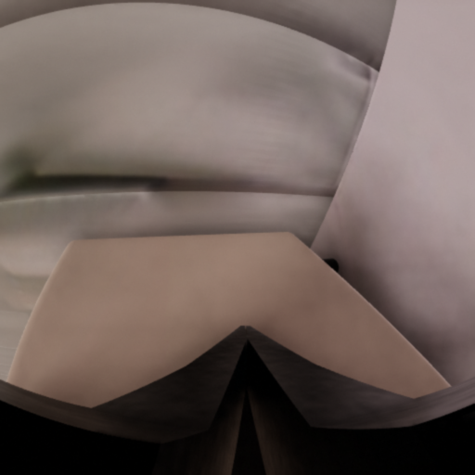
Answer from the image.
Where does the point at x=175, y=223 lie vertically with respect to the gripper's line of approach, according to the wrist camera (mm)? up: 42
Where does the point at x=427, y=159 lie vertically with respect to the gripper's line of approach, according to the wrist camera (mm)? up: 81
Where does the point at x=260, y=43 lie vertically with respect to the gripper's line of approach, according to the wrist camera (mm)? up: 143
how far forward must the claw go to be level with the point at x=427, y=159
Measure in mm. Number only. 25
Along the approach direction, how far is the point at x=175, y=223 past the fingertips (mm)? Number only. 89
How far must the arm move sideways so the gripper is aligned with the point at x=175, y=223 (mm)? left: 47
